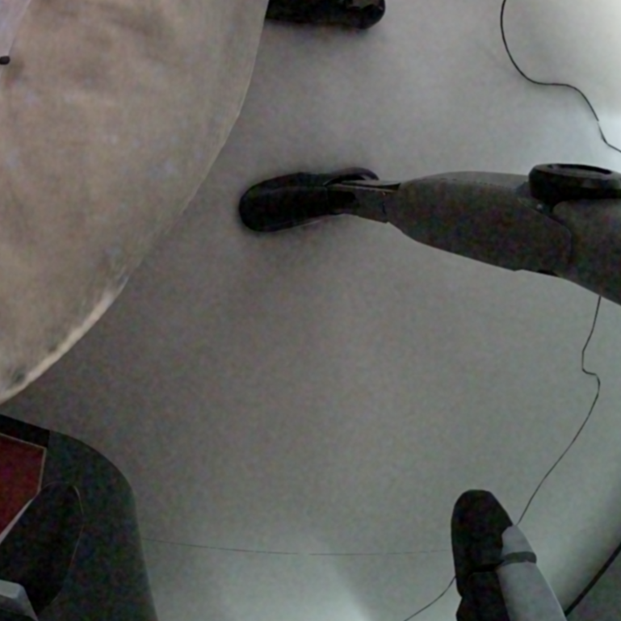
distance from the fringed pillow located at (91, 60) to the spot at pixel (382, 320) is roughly 608 millimetres
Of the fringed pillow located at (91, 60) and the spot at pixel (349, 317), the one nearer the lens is the fringed pillow located at (91, 60).
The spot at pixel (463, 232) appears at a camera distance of 339 millimetres.
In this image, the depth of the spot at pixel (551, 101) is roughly 720 millimetres.
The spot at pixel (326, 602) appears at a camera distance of 912 millimetres.
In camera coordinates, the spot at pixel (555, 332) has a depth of 956 millimetres.
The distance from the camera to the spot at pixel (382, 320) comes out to 683 millimetres.
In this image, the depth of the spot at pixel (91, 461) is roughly 495 millimetres.
